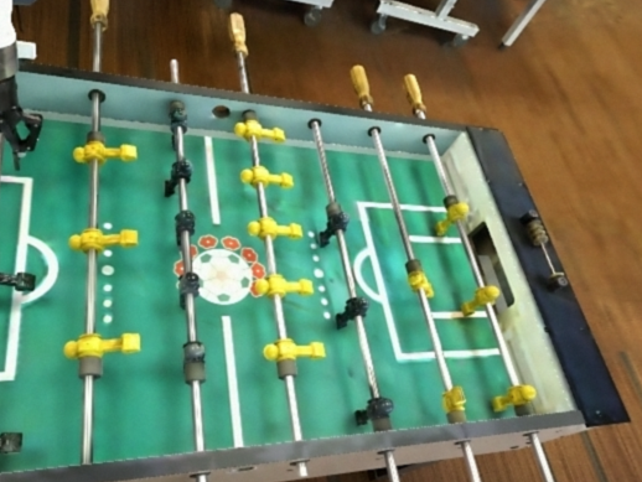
Operator: How far away does the surface at 146,198 sit from the point where this was shot?
Robot: 98.8 centimetres
Operator: What's the z-distance of the surface at 326,255 from the camera?
Robot: 106.9 centimetres
Operator: Find the distance between the surface at 238,139 and the camera.
Robot: 115.2 centimetres
Operator: How far away does the surface at 527,252 sit from the point where this was shot?
Robot: 112.4 centimetres
Operator: Estimate how far from the lens the surface at 315,207 is.
Robot: 112.9 centimetres
Operator: What depth does the camera see the surface at 402,321 at?
Robot: 104.8 centimetres
Operator: From where this photo was taken, how far away is the surface at 485,403?
Robot: 101.4 centimetres
Operator: distance the surface at 326,255 and the surface at 146,198
Robot: 37.6 centimetres
